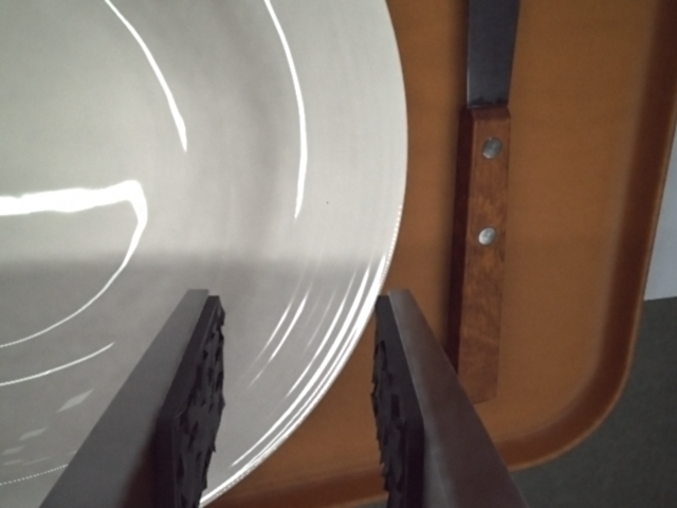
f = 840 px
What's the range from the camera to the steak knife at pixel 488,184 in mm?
roughly 236 mm
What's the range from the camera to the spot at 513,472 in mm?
roughly 1321 mm
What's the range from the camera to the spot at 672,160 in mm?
roughly 270 mm
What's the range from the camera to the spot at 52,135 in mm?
roughly 195 mm
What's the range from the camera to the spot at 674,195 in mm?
roughly 276 mm
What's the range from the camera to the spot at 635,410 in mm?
roughly 1344 mm
